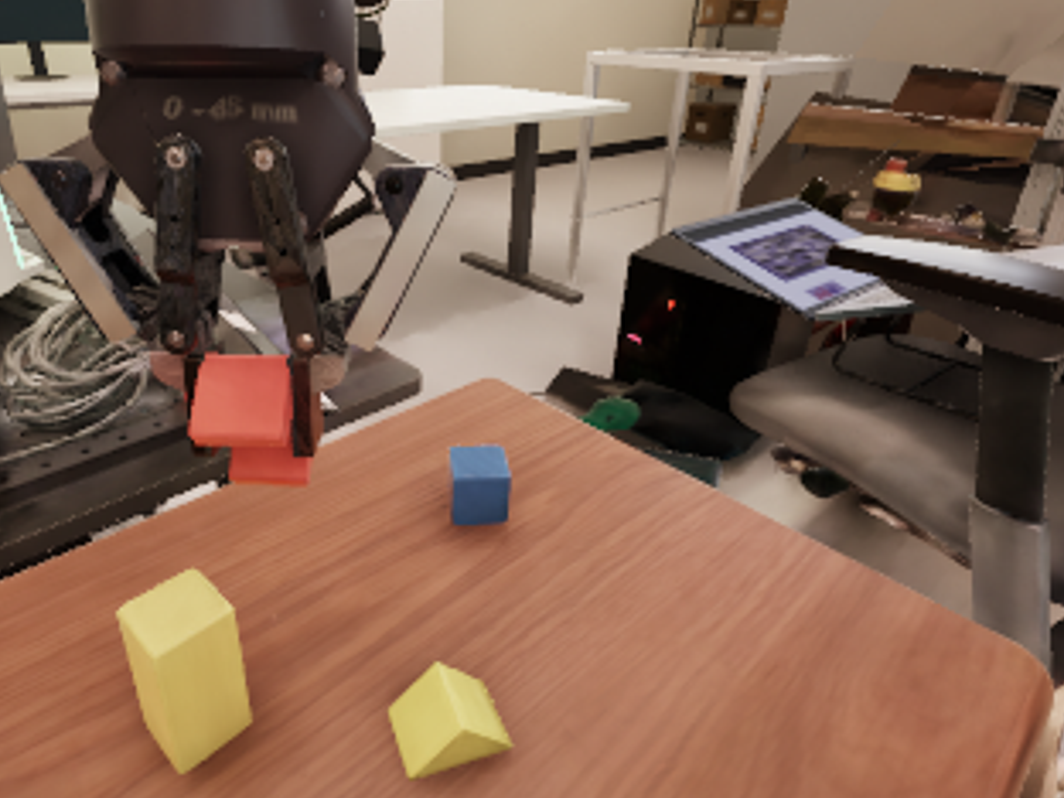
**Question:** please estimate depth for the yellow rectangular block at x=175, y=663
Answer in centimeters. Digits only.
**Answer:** 22.4

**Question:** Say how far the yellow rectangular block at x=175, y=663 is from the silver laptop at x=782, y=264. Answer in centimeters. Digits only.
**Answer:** 100.4

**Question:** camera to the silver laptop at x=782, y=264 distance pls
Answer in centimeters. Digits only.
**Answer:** 100.7

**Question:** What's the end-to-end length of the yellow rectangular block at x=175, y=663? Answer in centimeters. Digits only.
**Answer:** 6.5

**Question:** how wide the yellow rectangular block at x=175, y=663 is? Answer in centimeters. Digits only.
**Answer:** 3.5

